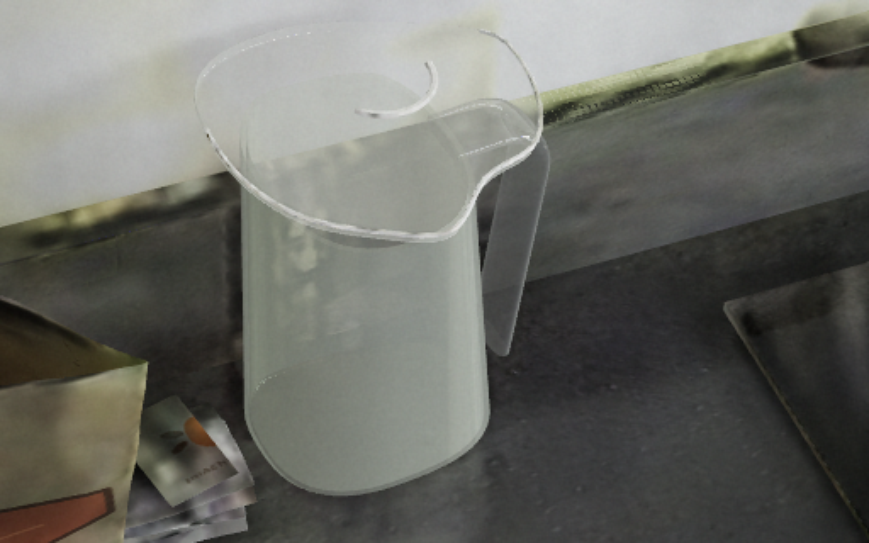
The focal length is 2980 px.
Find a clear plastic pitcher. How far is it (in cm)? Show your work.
Location: (364, 389)
Opposite edges: (242, 318), (517, 314)
Span in the image = √((517 - 242)² + (318 - 314)²) = 275 px
Physical span ≈ 12.0 cm
Depth = focal length × physical span / span in the image = 2980 × 12.0 / 275 = 130.0 cm
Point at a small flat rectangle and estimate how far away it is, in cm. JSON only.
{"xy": [167, 462], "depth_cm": 123.3}
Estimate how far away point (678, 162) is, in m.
1.346
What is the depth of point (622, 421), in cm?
131.0
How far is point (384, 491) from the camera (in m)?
1.277
